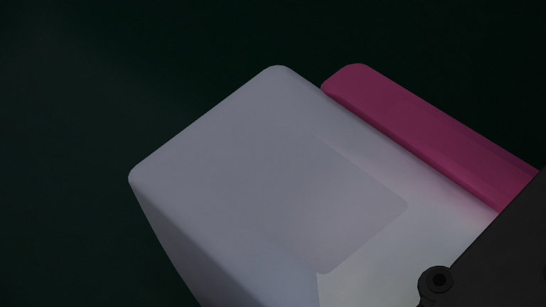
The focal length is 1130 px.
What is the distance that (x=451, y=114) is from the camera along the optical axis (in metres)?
0.581

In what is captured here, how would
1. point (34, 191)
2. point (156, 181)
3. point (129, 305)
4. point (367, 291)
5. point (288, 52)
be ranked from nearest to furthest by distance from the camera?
point (367, 291)
point (156, 181)
point (129, 305)
point (34, 191)
point (288, 52)

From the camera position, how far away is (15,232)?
56.7cm

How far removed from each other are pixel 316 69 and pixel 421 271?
30.6 centimetres

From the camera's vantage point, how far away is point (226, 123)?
36.2 cm

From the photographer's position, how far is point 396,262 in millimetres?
320

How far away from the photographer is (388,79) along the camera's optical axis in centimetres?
36.4

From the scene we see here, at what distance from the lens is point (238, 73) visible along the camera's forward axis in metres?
0.618

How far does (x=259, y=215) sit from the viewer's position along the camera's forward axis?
336 millimetres

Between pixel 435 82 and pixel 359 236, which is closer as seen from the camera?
pixel 359 236

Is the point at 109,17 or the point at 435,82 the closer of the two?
the point at 435,82

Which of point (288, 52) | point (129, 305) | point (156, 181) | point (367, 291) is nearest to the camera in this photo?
point (367, 291)

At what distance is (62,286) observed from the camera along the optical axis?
54.2cm

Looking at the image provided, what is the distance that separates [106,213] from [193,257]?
229 mm

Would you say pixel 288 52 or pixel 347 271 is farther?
pixel 288 52

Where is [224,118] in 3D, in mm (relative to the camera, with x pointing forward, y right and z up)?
(363, -16, 11)

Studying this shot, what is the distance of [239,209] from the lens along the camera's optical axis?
0.338m

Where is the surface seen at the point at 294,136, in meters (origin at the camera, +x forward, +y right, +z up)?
(0.354, 0.007, 0.005)

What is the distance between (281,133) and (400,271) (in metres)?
0.064

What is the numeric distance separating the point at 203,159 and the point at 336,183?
4.3cm

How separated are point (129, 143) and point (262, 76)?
23.3 centimetres

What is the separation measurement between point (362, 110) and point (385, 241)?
51 millimetres

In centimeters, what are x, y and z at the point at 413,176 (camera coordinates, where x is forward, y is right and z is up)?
(33.9, 4.2, -0.7)
